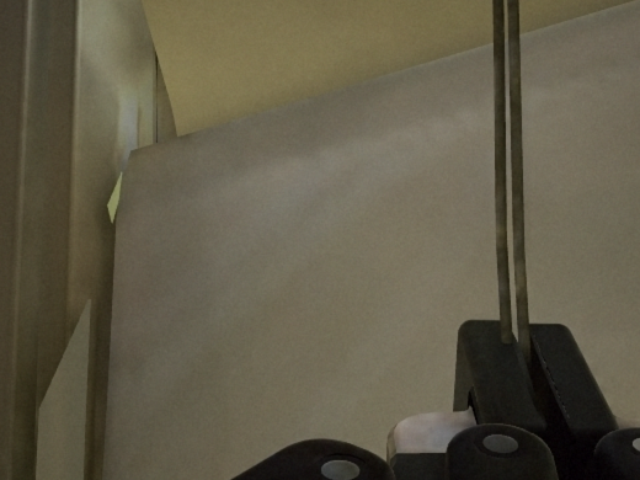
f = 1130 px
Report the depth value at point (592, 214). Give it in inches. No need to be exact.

11

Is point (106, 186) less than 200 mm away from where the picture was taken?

no

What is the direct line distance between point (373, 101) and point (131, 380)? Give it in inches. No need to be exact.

4

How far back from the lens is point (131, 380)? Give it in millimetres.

331

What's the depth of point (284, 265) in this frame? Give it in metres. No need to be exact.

0.32

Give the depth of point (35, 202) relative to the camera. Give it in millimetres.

353

